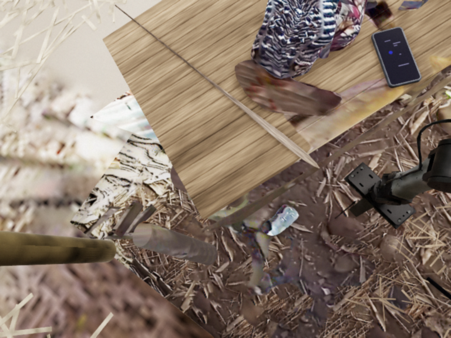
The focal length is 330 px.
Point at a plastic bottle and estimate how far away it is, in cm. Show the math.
Pixel: (280, 219)
Edge pixels: (267, 234), (294, 207)
Size in pixels = sqrt((294 - 267)^2 + (234 - 207)^2) = 38 px
Actual size: about 16.2 cm
Distance = focal length * actual size / size in pixels = 330 * 16.2 / 38 = 140.7 cm
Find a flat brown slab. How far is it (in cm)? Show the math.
Pixel: (256, 75)
Edge pixels: (235, 75), (326, 111)
Size in pixels = sqrt((326 - 235)^2 + (111 - 75)^2) = 98 px
Actual size: about 27.0 cm
Distance = focal length * actual size / size in pixels = 330 * 27.0 / 98 = 90.9 cm
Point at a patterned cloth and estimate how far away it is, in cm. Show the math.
Pixel: (292, 52)
Edge pixels: (257, 32), (329, 42)
Size in pixels = sqrt((329 - 257)^2 + (42 - 32)^2) = 73 px
Actual size: about 19.1 cm
Distance = focal length * actual size / size in pixels = 330 * 19.1 / 73 = 86.3 cm
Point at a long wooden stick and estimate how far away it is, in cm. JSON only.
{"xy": [283, 140], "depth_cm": 85.5}
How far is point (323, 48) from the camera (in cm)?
84.5
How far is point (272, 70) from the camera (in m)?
0.89
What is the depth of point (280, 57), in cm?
84.7
